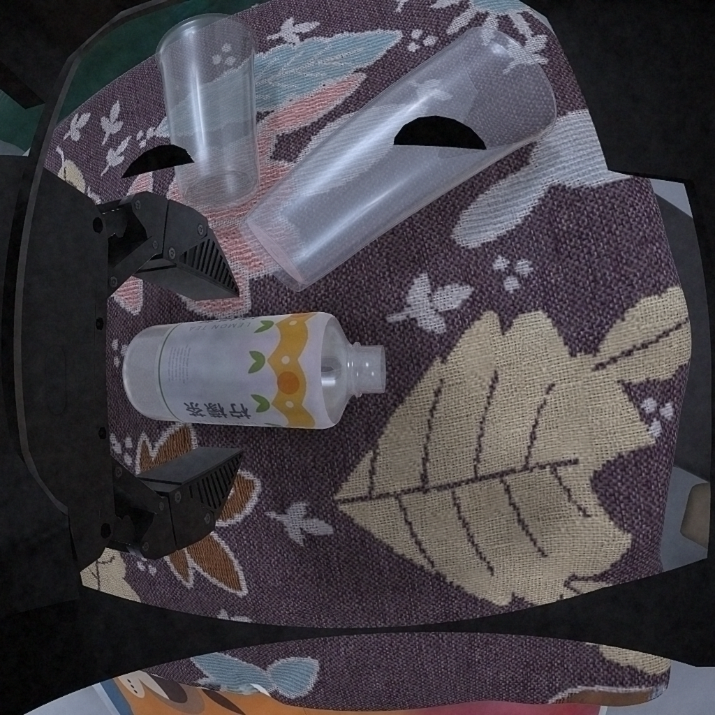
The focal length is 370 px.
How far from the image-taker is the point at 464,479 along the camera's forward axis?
222 mm

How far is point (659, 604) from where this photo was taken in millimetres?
10

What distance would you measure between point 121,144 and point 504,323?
0.395m

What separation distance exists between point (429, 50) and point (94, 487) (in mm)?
339

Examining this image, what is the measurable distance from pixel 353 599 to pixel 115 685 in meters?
0.424

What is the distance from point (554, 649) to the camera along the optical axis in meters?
0.187

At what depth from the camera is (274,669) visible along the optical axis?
0.786 ft

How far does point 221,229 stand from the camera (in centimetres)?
25.3

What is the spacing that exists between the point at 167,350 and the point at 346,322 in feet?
0.361

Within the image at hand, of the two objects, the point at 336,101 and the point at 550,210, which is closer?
the point at 550,210

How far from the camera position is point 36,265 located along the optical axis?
4.8cm

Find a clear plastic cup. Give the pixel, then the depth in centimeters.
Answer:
(350, 209), 17.8 centimeters

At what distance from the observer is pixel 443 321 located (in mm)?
224

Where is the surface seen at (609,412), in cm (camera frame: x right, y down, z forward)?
(15.4, 3.3, 18.8)

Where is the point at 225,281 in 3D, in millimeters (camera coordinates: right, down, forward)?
(-65, -38, 173)

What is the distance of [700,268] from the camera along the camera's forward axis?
42.0 centimetres

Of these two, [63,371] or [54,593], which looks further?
[63,371]

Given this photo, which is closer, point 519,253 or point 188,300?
point 519,253
